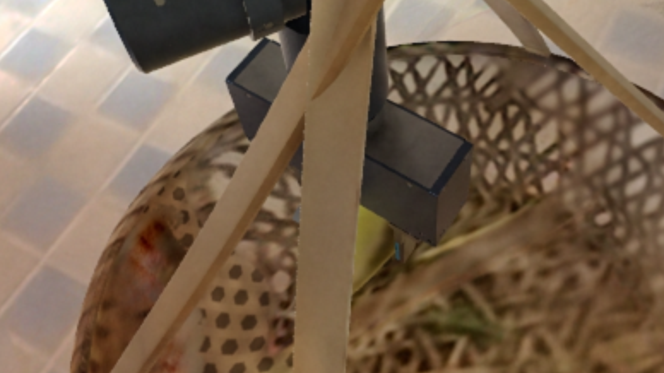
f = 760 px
In the real scene, the spot at pixel x=219, y=361 and the spot at pixel x=432, y=52 are separated by 0.305 m, point to point.
Judging by eye, the spot at pixel x=223, y=353 is 0.625 m from the camera.
The z-distance from the camera to the spot at pixel x=291, y=187 is 0.659 m.
The spot at pixel x=569, y=365 lies at roughly 0.589 m from the camera.
Of the spot at pixel x=319, y=207 and the spot at pixel x=577, y=149, nearest the camera position is the spot at pixel x=319, y=207.
In camera coordinates, the spot at pixel x=219, y=361 has a depth of 0.622 m.
The distance between the lens and the spot at pixel x=432, y=52 is 0.618 m.
The straight-line distance between the spot at pixel x=319, y=207 and the spot at pixel x=569, y=365 is 0.416 m.
